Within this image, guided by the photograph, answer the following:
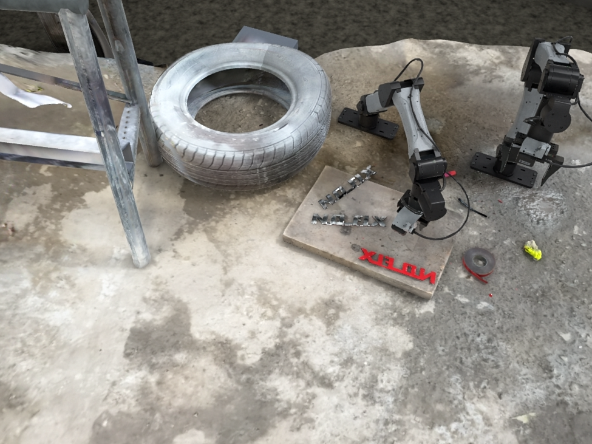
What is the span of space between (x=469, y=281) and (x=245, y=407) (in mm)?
706

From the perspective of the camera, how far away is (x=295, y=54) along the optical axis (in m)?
1.97

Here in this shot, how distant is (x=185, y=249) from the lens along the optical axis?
1761 millimetres

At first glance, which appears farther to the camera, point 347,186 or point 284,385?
point 347,186

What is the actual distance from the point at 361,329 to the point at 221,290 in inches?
15.81

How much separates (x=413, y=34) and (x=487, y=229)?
1357 millimetres

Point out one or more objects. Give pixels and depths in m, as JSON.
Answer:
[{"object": "red letter word", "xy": [380, 261], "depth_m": 1.681}, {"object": "tape roll", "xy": [479, 251], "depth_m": 1.735}, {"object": "silver letter strip", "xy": [332, 222], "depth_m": 1.759}, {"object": "flat rectangular slab", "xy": [384, 200], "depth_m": 1.809}, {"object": "gray metal stand", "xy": [113, 161], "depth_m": 1.418}, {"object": "gray car tire", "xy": [177, 96], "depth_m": 1.902}]

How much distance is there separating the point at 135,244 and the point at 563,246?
122.1 centimetres

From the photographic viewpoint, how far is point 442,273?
5.476 feet

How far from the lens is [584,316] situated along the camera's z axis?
1635 millimetres

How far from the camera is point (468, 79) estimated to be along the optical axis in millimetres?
2148

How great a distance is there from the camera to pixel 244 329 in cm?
161.9

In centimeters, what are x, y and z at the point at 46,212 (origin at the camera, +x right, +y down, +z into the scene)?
(-76.0, -3.0, 183.7)

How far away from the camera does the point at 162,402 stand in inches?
59.50

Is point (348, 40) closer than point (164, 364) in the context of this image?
No

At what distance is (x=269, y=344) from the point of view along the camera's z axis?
1.59m

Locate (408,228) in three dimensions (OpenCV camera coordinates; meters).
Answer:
(0.297, 0.016, 1.598)

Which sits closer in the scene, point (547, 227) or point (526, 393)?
point (526, 393)
